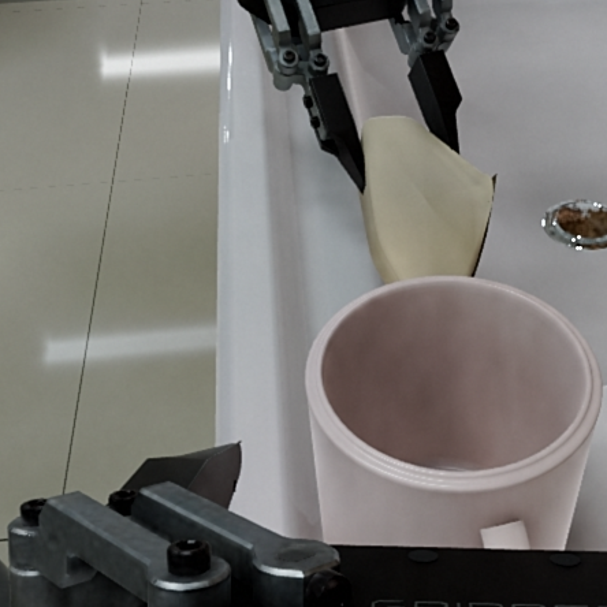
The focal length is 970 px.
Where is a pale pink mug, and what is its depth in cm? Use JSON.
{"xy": [417, 398], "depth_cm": 33.2}
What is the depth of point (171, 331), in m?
1.545
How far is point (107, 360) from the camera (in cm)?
149.8
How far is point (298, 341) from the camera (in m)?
0.401
